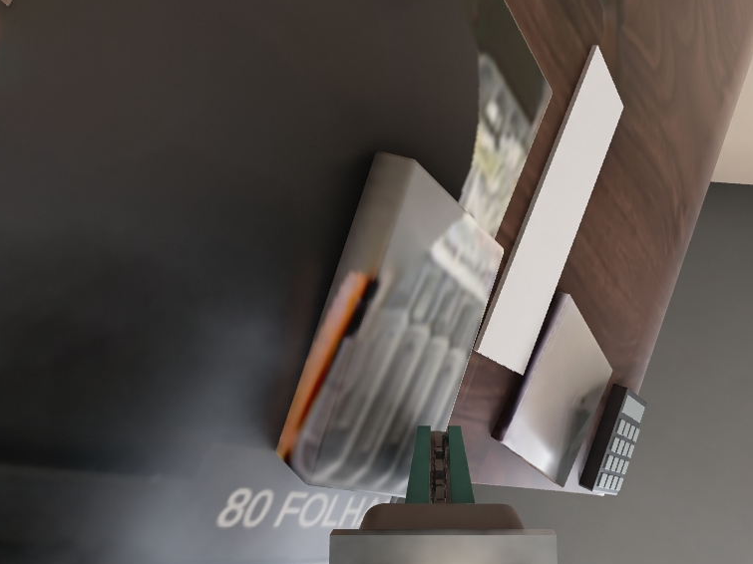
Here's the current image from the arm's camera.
From the wrist camera view, is the calculator @ column 601, row 455 on the gripper's left side? Answer yes or no.
=> no
pointing line of jaws within 0.027 meters of the long white slab @ column 538, row 267
Answer yes or no.
=> no
What is the depth gap between the gripper fingertips and the calculator @ column 601, row 455, along the approach direction only? Round it.
=> Still 0.20 meters.
Fingers closer to the silver-beige square slab @ column 550, row 410 or the point at column 528, row 371?
=> Looks like the point at column 528, row 371.
What is the Euclidean distance from the gripper fingertips to the point at column 627, row 115? Round it.
=> approx 0.26 meters
